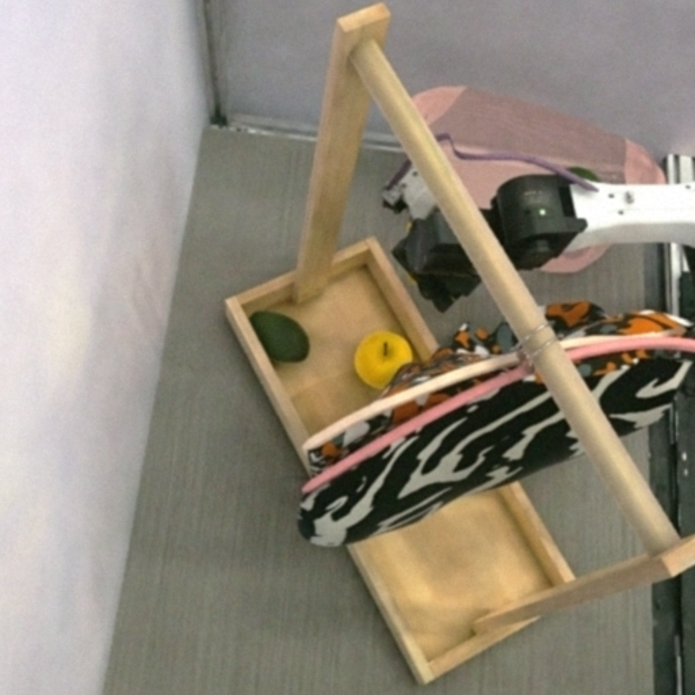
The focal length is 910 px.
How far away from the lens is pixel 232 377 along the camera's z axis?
1290mm

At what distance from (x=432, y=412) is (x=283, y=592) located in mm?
500

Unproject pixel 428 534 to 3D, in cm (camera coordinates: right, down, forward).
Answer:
(11.0, 25.3, 122.7)

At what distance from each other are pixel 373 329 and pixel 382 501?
458mm

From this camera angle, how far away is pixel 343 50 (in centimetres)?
82.0

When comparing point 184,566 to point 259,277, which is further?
point 259,277

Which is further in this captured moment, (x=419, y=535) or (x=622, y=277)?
(x=622, y=277)

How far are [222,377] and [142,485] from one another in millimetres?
185

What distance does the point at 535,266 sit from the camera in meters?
0.923

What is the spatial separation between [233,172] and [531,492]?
65.4 centimetres

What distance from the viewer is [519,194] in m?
0.903

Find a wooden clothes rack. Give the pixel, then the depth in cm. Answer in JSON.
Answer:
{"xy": [351, 304], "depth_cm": 133.7}

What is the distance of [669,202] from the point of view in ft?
3.042

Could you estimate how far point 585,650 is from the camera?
119.4cm

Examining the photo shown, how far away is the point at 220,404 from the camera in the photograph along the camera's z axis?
4.184ft

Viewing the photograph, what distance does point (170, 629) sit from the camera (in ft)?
3.826

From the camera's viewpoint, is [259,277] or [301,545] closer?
[301,545]

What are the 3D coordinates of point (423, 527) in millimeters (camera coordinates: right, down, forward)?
(103, 244, 1230)
